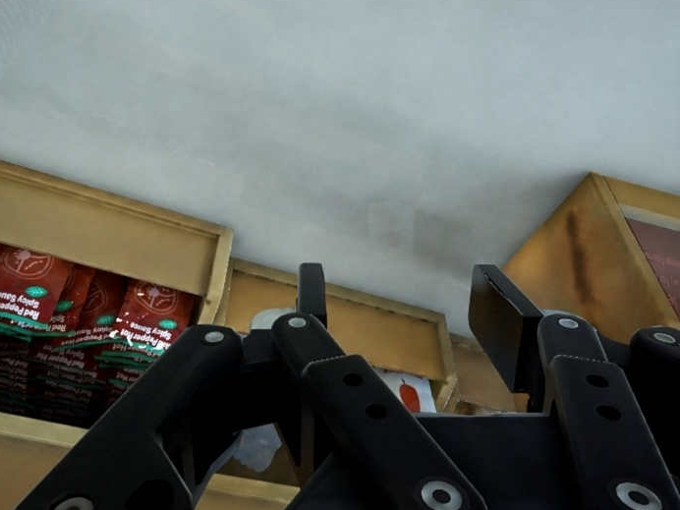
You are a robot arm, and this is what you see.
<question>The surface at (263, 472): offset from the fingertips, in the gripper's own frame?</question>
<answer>Left by 57 millimeters, then down by 242 millimeters, then forward by 190 millimeters.</answer>
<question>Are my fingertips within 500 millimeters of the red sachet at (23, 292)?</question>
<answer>Yes.</answer>
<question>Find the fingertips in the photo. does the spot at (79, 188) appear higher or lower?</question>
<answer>Higher.</answer>
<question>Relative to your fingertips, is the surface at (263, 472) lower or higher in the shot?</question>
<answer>Lower.</answer>
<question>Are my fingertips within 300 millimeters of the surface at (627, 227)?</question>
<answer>Yes.</answer>
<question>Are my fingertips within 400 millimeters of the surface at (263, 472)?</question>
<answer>Yes.</answer>
